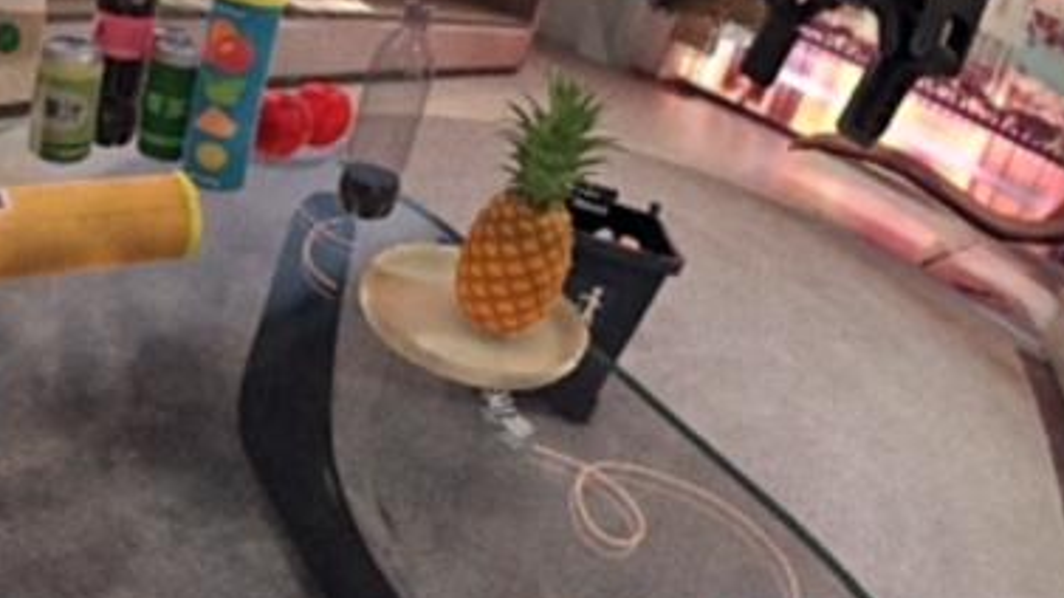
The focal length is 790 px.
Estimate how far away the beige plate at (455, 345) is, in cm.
67.3
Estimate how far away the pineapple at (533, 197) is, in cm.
63.6
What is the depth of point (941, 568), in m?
1.093
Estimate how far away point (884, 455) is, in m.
1.404
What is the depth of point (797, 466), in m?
1.295
